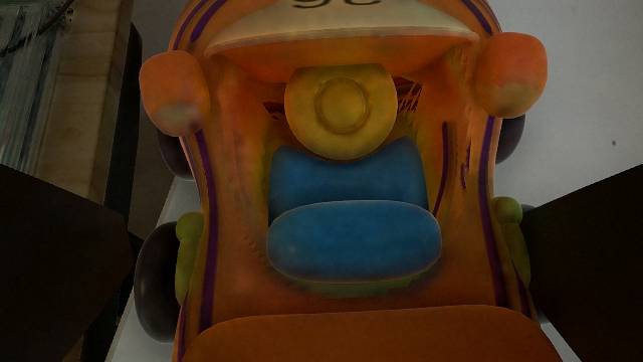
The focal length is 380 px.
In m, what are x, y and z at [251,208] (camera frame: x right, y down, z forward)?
(-0.013, 0.005, 0.072)

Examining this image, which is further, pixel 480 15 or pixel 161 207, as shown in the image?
pixel 161 207

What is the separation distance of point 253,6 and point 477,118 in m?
0.046

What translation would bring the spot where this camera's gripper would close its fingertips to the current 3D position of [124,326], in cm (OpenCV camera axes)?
(-5.5, 3.0, 3.2)

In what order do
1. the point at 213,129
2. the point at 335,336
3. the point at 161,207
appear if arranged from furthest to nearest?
the point at 161,207 > the point at 213,129 > the point at 335,336

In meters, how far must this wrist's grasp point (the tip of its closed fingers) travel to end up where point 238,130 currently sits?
0.026

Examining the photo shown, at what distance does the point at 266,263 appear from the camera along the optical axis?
6.2 cm

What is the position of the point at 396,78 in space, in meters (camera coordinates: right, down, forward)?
(0.016, -0.022, 0.084)

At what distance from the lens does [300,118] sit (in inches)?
2.84

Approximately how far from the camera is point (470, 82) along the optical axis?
6.9 cm

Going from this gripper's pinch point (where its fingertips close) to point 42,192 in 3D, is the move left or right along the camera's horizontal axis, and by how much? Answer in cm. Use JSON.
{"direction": "left", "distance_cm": 3.7}

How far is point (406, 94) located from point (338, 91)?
22 millimetres

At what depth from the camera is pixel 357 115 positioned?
7.2 centimetres

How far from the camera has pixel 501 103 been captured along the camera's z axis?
0.067 m

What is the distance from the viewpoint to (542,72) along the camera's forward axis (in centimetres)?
6.4

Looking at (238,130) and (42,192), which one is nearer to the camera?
(42,192)

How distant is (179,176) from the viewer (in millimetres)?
107

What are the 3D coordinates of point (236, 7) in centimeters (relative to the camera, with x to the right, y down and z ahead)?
(-1.6, -3.3, 7.3)

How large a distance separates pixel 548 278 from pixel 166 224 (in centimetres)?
8.1

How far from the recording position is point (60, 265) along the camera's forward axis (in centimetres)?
5.5

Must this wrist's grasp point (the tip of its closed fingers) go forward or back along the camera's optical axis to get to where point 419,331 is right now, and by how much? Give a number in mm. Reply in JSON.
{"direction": "back", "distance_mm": 25}

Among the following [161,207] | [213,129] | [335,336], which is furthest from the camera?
[161,207]

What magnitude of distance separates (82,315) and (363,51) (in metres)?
0.061

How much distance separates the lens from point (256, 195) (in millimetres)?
79

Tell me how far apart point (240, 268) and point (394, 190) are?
32 mm

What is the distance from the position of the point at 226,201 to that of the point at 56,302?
0.092ft
